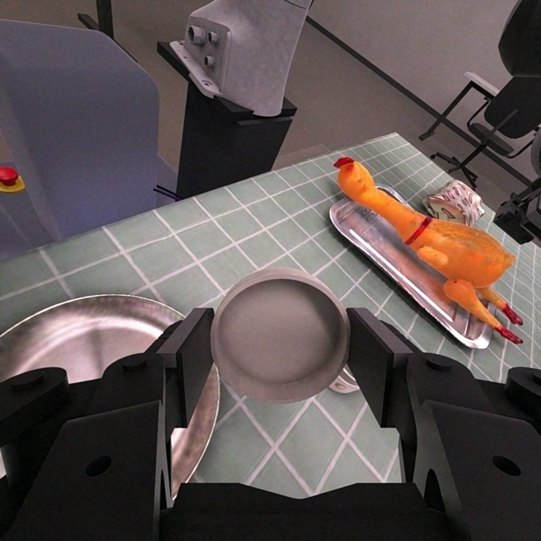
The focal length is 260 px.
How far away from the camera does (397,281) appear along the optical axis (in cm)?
31.1

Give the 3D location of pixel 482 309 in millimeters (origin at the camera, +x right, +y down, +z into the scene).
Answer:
(268, 50, 329)

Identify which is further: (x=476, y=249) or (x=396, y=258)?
(x=396, y=258)

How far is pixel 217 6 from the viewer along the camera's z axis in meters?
0.377

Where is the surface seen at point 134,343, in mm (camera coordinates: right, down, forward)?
(-97, 52, 185)

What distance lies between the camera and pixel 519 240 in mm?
188

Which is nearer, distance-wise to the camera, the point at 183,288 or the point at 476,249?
the point at 183,288

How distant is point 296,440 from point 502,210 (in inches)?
9.60

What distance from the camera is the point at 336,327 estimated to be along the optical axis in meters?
0.106

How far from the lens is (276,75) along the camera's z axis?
1.342ft

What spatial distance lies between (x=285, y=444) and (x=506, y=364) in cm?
31.9

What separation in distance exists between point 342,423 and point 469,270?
9.66 inches

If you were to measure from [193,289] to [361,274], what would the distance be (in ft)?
0.668

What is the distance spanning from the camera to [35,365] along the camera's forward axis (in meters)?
0.158

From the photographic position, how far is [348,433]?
20.7 centimetres

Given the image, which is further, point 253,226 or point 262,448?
point 253,226

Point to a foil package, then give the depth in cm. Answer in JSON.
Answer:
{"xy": [467, 206], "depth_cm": 48.1}

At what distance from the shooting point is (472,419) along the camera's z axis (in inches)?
1.41

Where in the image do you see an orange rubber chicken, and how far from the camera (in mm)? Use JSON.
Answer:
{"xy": [475, 253], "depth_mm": 309}
